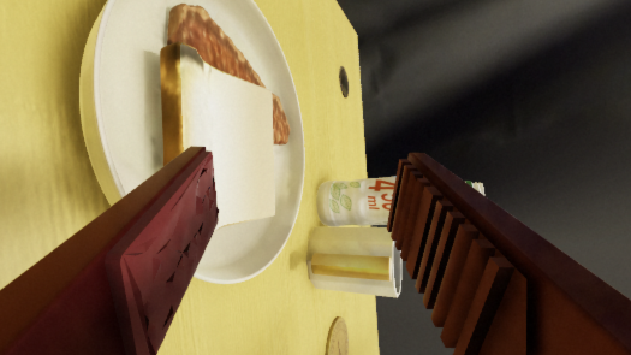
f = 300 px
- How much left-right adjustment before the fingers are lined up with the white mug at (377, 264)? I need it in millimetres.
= right: 79
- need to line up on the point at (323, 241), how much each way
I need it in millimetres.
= right: 33 and down: 182
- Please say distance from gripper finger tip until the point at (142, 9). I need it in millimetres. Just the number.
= 166
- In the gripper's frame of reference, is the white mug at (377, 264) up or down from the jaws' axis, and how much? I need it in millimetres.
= down: 156
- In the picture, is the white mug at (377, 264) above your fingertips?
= no
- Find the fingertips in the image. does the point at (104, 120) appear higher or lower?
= higher
